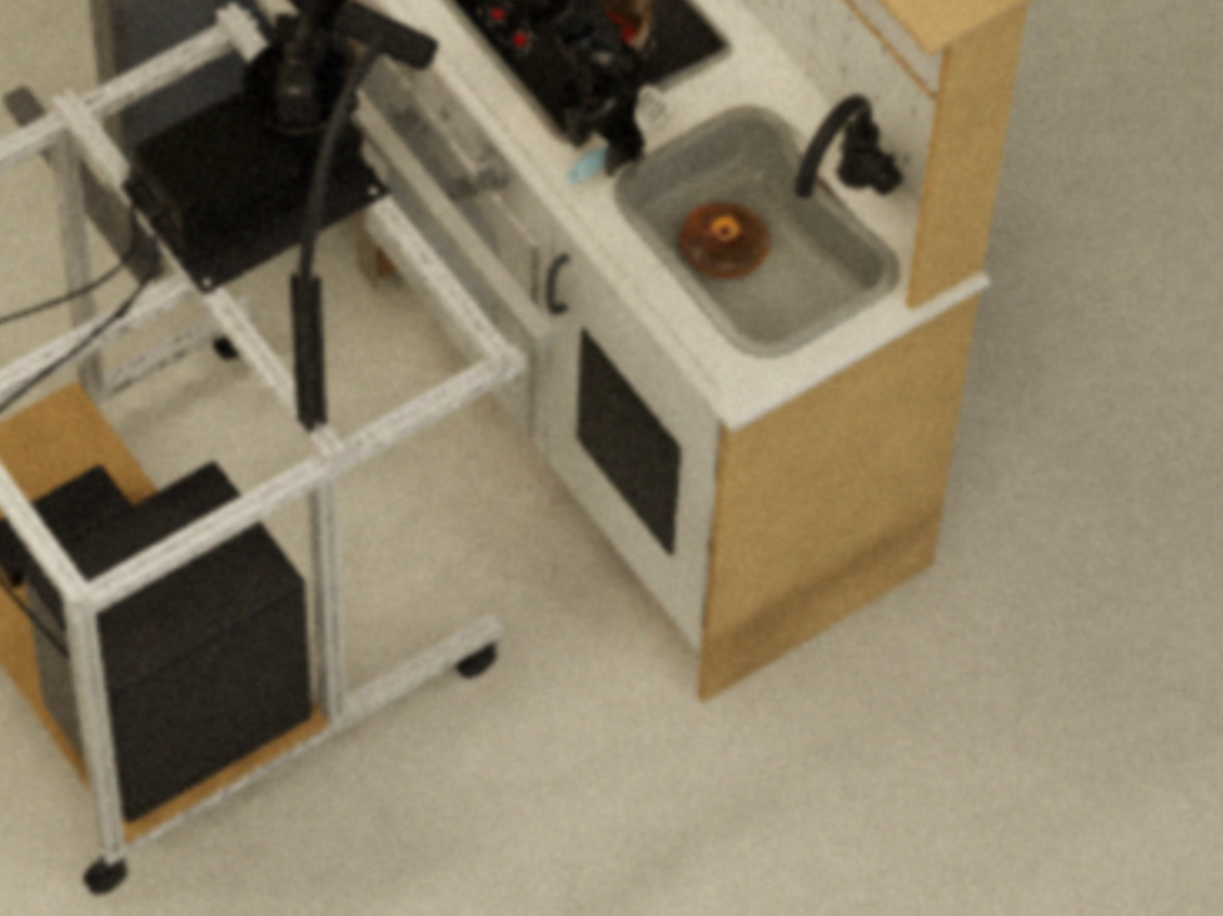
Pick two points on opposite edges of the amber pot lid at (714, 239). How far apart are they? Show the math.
True size ≈ 8.1 cm
Endpoints: (679, 239), (767, 239)
Size in pixels = 767 − 679 = 88 px
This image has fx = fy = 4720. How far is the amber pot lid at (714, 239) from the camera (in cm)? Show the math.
Distance = focal length × true size / size in pixels = 4720 × 8.1 / 88 = 434.5 cm
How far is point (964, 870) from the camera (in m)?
4.51
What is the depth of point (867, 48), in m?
4.23
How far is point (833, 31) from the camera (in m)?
4.27
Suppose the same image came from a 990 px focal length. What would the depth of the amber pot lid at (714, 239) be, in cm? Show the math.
Distance = focal length × true size / size in pixels = 990 × 8.1 / 88 = 91.1 cm
